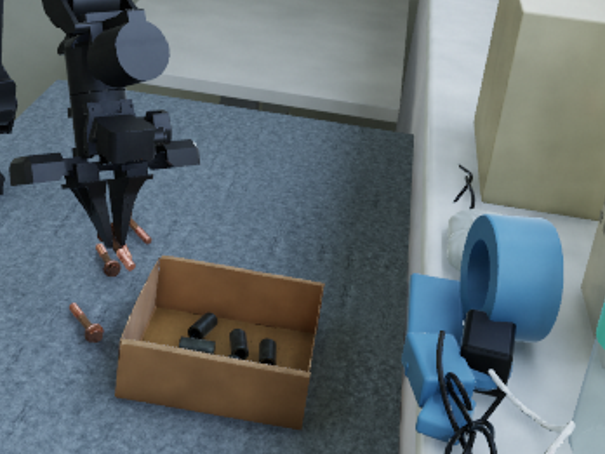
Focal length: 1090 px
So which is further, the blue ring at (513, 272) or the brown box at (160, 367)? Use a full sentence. In this photo, of the blue ring at (513, 272) and the brown box at (160, 367), the more distant one is the brown box.
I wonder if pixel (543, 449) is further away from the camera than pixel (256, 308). No
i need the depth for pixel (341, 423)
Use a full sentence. Relative to the camera, pixel (341, 423) sits at a depth of 105.5 centimeters.
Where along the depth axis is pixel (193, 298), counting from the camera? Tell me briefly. The distance between the lens and pixel (193, 298) is 118.7 centimeters.
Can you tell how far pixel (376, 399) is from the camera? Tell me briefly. The z-distance from the camera to pixel (376, 399) is 110.0 centimeters.
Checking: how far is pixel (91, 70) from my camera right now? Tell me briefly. The z-distance from the camera to pixel (91, 70) is 103.6 centimeters.
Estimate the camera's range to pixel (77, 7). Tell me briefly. Measured from the camera, pixel (77, 7) is 104.9 centimeters away.
